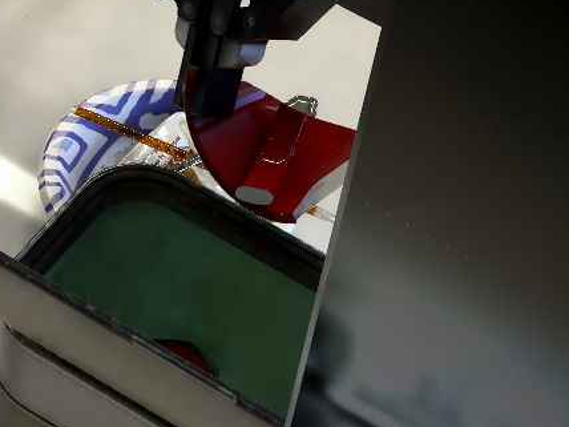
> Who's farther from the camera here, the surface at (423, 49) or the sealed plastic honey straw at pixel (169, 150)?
the sealed plastic honey straw at pixel (169, 150)
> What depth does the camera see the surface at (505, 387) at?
46.7 cm
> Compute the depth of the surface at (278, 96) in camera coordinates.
126.7 cm
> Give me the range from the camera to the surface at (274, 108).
92.0 cm
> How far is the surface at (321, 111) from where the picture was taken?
126.4 cm
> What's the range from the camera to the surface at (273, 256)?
92.9 cm
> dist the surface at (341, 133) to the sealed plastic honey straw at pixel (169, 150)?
26.4 cm
